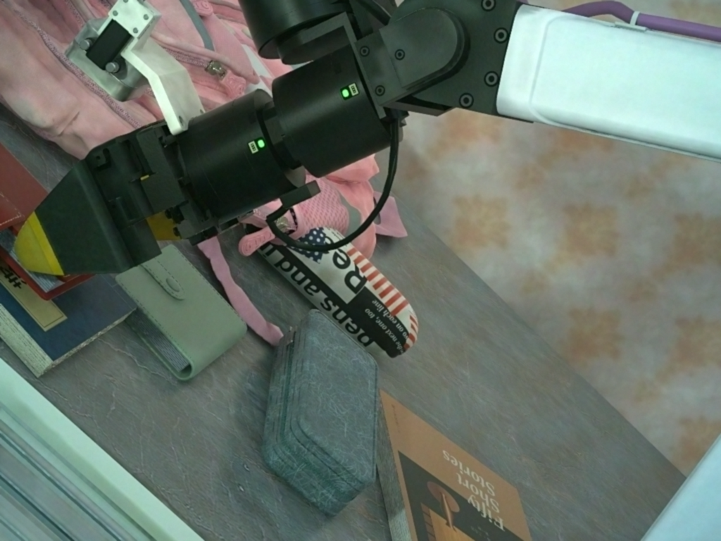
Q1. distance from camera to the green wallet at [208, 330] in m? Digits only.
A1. 1.22

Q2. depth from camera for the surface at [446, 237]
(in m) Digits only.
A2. 1.75

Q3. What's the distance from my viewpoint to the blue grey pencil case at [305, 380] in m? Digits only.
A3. 1.22

